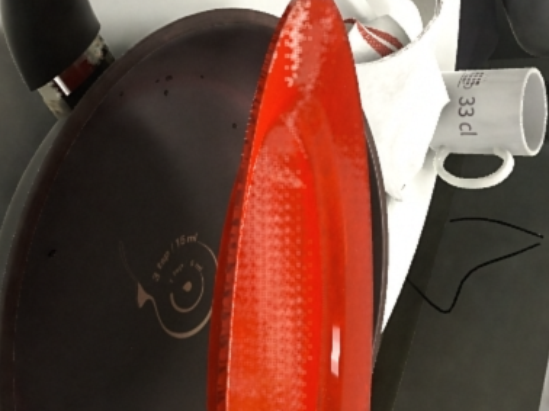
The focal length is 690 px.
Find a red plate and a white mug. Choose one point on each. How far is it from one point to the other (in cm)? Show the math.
Red plate: at (278, 230), depth ≈ 25.7 cm
White mug: at (516, 118), depth ≈ 61.8 cm
Gap in the image plane ≈ 22.7 cm
Depth gap = 61.8 - 25.7 = 36.1 cm
Distance = √(gap in the image plane² + depth gap²) = √(22.7² + 36.1²) = 42.6 cm
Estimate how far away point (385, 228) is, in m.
0.496
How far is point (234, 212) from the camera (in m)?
0.149
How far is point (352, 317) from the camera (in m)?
0.360
